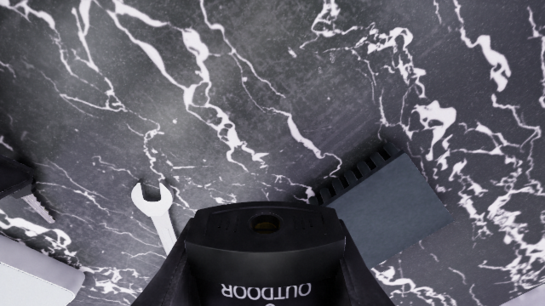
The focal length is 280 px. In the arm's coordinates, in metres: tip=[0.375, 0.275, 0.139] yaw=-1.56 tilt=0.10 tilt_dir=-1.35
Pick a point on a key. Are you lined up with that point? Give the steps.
Key: pixel (26, 192)
Going straight down, the gripper lands at: (256, 132)
Offset right in the image ≈ -0.178 m
Offset up in the image ≈ -0.038 m
Image right, in the arm's axes = (cos(yaw), sin(yaw)) = (cos(-1.56), sin(-1.56)) = (0.011, -1.000)
Image up, in the arm's axes = (-sin(yaw), cos(yaw)) = (1.000, 0.011)
Move = offset right * image right + offset up * image up = -0.178 * (0.011, -1.000) + (-0.038) * (1.000, 0.011) = (-0.040, 0.178) m
New position = tip + move = (0.375, 0.275) + (-0.040, 0.178) = (0.335, 0.453) m
Distance to move = sqrt((-0.040)^2 + 0.178^2) = 0.182 m
Lined up (within 0.02 m)? 0.182 >= 0.02, so no
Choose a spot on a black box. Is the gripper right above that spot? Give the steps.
Black box: pixel (392, 184)
Going straight down, the gripper lands at: (256, 132)
Offset right in the image ≈ 0.108 m
Offset up in the image ≈ -0.041 m
Image right, in the arm's axes = (cos(yaw), sin(yaw)) = (cos(-1.56), sin(-1.56)) = (0.011, -1.000)
Image up, in the arm's axes = (-sin(yaw), cos(yaw)) = (1.000, 0.011)
Move = offset right * image right + offset up * image up = 0.108 * (0.011, -1.000) + (-0.041) * (1.000, 0.011) = (-0.040, -0.108) m
New position = tip + move = (0.375, 0.275) + (-0.040, -0.108) = (0.335, 0.167) m
Distance to move = sqrt((-0.040)^2 + (-0.108)^2) = 0.115 m
Lined up (within 0.02 m)? 0.115 >= 0.02, so no
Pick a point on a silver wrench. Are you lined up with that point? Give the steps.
Silver wrench: pixel (162, 202)
Going straight down, the gripper lands at: (256, 132)
Offset right in the image ≈ -0.082 m
Offset up in the image ≈ -0.058 m
Image right, in the arm's axes = (cos(yaw), sin(yaw)) = (cos(-1.56), sin(-1.56)) = (0.011, -1.000)
Image up, in the arm's axes = (-sin(yaw), cos(yaw)) = (1.000, 0.011)
Move = offset right * image right + offset up * image up = -0.082 * (0.011, -1.000) + (-0.058) * (1.000, 0.011) = (-0.059, 0.081) m
New position = tip + move = (0.375, 0.275) + (-0.059, 0.081) = (0.316, 0.356) m
Distance to move = sqrt((-0.059)^2 + 0.081^2) = 0.100 m
Lined up (within 0.02 m)? 0.100 >= 0.02, so no
